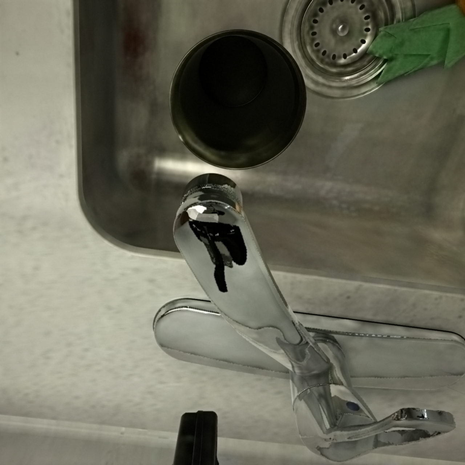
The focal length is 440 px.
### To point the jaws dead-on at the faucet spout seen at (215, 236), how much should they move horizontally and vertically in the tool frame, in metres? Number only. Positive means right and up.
[+0.005, +0.063]

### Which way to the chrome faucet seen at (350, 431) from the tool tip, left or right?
right

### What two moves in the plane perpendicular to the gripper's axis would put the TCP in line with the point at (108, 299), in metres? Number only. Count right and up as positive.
[-0.086, -0.038]

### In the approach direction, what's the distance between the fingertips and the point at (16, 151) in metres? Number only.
0.167

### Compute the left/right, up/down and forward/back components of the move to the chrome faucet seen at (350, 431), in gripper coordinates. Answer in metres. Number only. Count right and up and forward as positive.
[+0.071, -0.056, +0.071]

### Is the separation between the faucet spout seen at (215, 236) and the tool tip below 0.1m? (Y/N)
Y

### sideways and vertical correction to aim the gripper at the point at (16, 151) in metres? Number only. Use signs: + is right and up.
[-0.129, +0.078]

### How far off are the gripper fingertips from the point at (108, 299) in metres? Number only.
0.217

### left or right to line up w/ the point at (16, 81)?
left

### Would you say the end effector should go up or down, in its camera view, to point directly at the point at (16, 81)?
up

